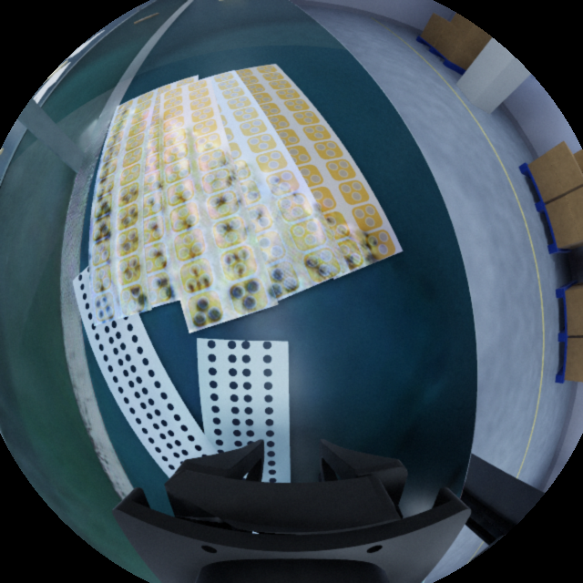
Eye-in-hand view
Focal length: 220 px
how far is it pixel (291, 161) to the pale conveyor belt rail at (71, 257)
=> About 28.1 centimetres
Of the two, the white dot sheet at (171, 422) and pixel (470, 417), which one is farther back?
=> Pixel (470, 417)
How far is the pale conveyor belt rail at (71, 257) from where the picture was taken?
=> About 17.3 centimetres
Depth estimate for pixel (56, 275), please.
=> About 17.2 centimetres
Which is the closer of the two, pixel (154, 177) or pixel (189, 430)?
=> Pixel (189, 430)
